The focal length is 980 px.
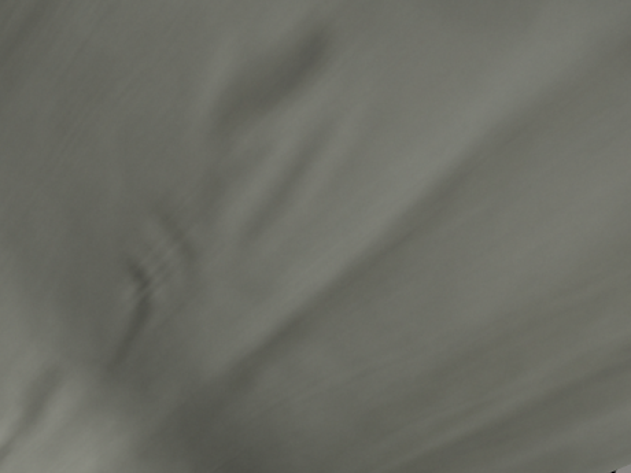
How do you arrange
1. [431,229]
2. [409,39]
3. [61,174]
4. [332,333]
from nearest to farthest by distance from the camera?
[409,39] < [431,229] < [332,333] < [61,174]

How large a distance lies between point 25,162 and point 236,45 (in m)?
0.10

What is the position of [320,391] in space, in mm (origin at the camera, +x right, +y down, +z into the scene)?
(1, 47, 298)

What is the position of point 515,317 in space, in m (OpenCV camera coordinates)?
(0.051, 0.021, 0.251)

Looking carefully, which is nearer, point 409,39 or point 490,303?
point 409,39

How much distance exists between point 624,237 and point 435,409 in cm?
8.1

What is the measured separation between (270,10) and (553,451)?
0.14 meters

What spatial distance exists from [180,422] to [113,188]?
90mm

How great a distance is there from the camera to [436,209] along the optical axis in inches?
9.74

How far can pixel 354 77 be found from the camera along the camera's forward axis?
242mm

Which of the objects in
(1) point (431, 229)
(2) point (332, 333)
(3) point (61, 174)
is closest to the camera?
(1) point (431, 229)

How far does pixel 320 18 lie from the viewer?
0.24 metres

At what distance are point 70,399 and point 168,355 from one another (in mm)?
63

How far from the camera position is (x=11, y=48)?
0.30m

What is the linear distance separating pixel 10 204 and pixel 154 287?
0.201ft

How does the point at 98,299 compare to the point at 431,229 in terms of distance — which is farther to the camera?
the point at 98,299

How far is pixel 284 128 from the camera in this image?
0.850ft

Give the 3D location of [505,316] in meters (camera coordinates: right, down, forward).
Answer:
(0.049, 0.020, 0.252)

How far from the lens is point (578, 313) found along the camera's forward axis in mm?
241

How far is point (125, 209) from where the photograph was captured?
0.30m

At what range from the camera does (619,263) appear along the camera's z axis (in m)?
0.23

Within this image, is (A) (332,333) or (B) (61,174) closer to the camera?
(A) (332,333)

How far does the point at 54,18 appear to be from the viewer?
0.925 feet
